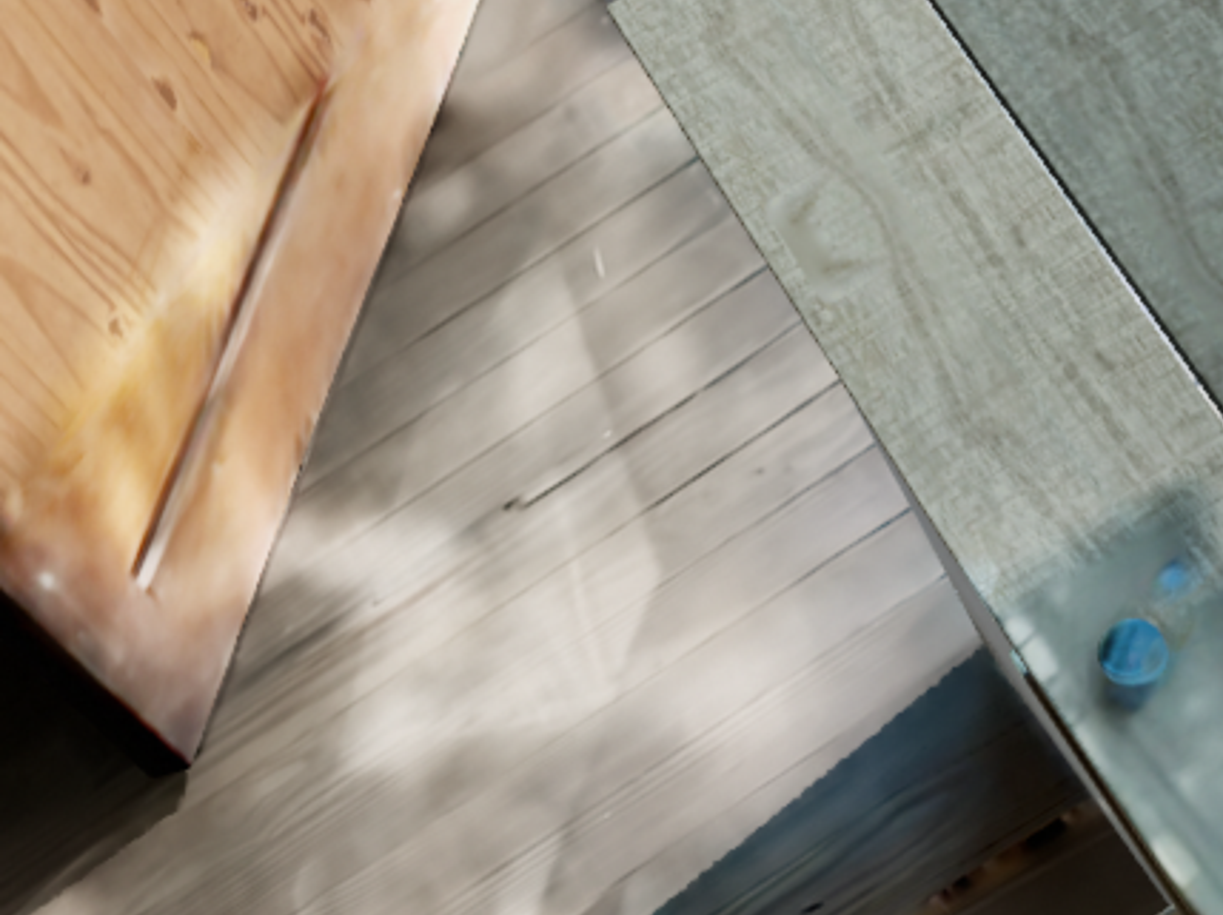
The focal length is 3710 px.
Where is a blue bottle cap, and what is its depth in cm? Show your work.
Position in the image: (1136, 639)
Edges: (1107, 678), (1157, 628)
Size in pixels = sqrt((1157 - 1107)^2 + (678 - 628)^2) = 71 px
Physical size: about 3.2 cm
Distance = focal length * physical size / size in pixels = 3710 * 3.2 / 71 = 167.2 cm
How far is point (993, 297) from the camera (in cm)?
183.8
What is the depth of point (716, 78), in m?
1.94
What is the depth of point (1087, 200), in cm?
184.7
